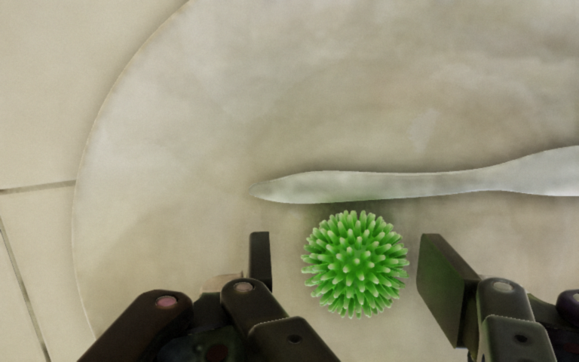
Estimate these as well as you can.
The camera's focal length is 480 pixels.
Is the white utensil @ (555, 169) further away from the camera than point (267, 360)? Yes
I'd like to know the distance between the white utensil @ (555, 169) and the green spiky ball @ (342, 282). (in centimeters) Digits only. 7.7
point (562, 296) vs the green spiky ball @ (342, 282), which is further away green spiky ball @ (342, 282)
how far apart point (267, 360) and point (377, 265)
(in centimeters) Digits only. 7.6
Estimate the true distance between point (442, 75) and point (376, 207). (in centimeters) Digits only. 5.3
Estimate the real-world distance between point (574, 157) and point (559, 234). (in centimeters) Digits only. 4.0
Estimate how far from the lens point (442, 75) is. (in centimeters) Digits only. 16.3
